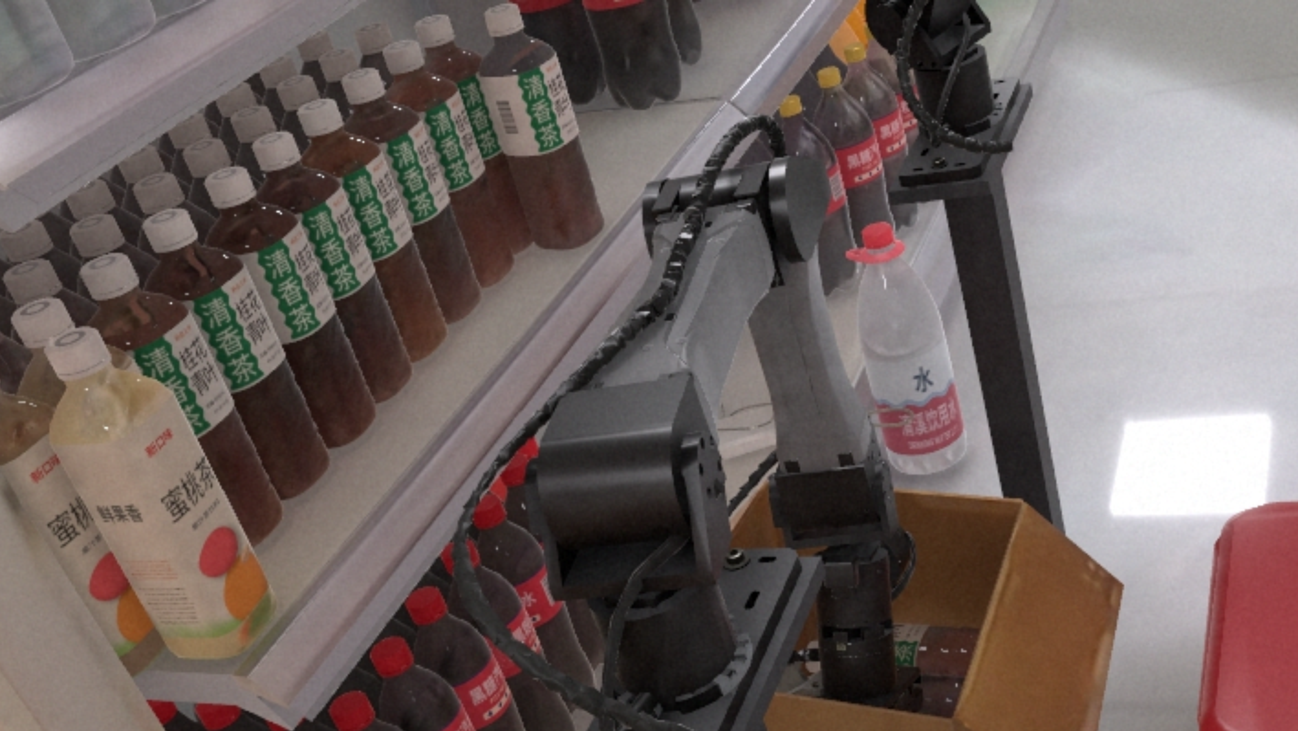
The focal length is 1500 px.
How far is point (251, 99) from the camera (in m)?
1.176
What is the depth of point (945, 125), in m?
1.249
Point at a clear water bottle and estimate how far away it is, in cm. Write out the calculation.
Location: (883, 330)
Edges: (866, 367), (948, 348)
Size in pixels = √((948 − 866)² + (367 − 348)²) = 84 px
Physical size ≈ 9.8 cm
Depth = focal length × physical size ÷ size in pixels = 1500 × 9.8 ÷ 84 = 175.0 cm
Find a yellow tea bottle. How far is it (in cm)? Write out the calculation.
Location: (220, 609)
Edges: (87, 375), (244, 652)
Size in pixels = √((244 − 87)² + (652 − 375)²) = 318 px
Physical size ≈ 18.4 cm
Depth = focal length × physical size ÷ size in pixels = 1500 × 18.4 ÷ 318 = 86.8 cm
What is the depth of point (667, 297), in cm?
77.3
